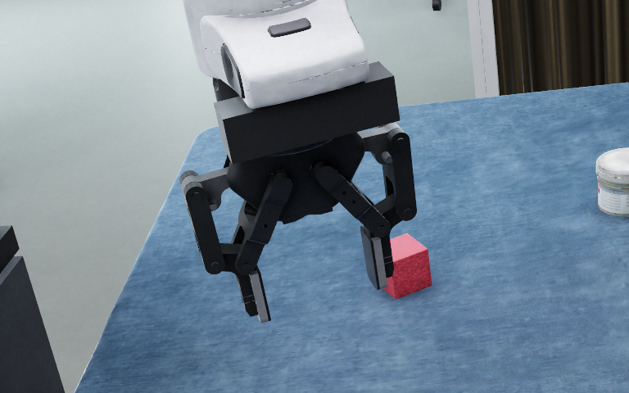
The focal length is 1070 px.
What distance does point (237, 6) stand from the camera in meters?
0.545

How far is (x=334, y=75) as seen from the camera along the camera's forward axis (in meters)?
0.521

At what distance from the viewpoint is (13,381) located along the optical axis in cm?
100.5

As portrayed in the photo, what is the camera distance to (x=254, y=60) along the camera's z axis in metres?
0.520

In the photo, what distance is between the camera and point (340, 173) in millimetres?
631

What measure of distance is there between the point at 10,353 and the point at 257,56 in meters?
0.587

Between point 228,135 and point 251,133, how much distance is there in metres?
0.011

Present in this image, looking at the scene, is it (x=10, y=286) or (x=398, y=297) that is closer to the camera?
(x=398, y=297)

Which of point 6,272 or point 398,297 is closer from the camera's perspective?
point 398,297

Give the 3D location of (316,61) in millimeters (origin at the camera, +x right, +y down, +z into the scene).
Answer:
(1, -65, 517)

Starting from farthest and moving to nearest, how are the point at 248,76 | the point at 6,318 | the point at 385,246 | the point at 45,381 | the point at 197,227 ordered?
the point at 45,381 → the point at 6,318 → the point at 385,246 → the point at 197,227 → the point at 248,76

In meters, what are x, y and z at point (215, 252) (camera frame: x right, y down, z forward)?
(-0.058, 0.033, 0.630)

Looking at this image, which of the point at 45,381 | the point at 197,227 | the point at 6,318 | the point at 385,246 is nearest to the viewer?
the point at 197,227

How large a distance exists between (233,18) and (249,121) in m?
0.057

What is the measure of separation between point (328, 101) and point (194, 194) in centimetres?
11.4

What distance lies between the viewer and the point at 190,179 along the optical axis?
2.029 ft

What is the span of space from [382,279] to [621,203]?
33.9 centimetres

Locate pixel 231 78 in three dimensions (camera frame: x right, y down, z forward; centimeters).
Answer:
(-4.3, -6.1, 54.6)

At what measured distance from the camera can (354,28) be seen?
534 mm

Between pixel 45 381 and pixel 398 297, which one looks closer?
pixel 398 297

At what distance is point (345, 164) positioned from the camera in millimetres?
630

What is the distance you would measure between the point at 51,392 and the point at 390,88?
2.191 ft

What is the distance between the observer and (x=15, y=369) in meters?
1.010
